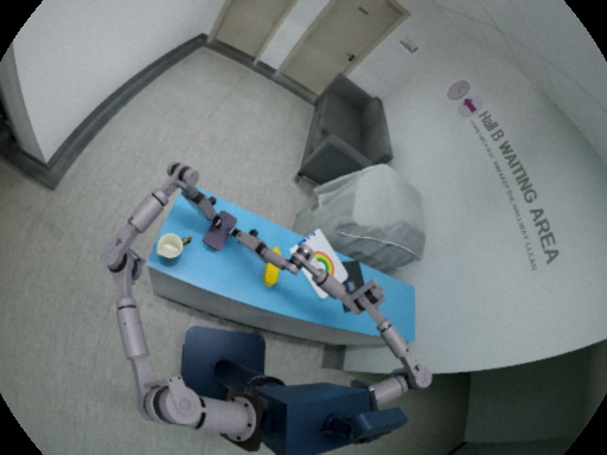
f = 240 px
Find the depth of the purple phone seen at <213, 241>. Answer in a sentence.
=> The range from the camera to the purple phone seen at <213, 241> is 86.2cm.
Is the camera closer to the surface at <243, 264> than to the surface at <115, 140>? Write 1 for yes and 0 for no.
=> 1
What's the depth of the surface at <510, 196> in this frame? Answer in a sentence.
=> Seen from the camera, the surface at <510, 196> lies at a depth of 116.3cm.
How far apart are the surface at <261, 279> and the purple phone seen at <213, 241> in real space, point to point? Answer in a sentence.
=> The real-world distance between the surface at <261, 279> and the purple phone seen at <213, 241> is approximately 25.7cm.
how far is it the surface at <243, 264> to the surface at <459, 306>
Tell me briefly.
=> The surface at <243, 264> and the surface at <459, 306> are 133.0cm apart.
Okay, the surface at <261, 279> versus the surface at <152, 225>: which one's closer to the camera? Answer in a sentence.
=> When the surface at <261, 279> and the surface at <152, 225> are compared by distance to the camera, the closer is the surface at <261, 279>.
